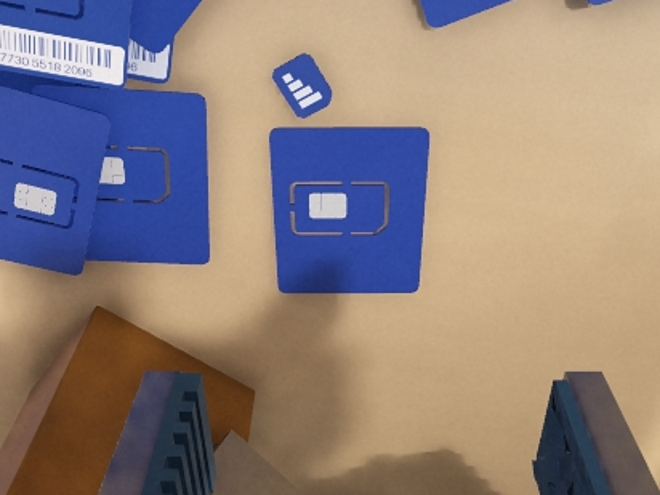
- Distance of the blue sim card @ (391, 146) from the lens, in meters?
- The blue sim card @ (391, 146) sits about 0.19 meters away.
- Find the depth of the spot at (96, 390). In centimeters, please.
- 20 centimeters.
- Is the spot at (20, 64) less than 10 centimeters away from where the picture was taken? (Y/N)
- N
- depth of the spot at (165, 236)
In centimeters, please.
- Looks like 20 centimeters.
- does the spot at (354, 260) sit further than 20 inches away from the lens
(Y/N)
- N
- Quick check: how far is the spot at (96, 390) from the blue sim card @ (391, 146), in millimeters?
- ~107 millimeters
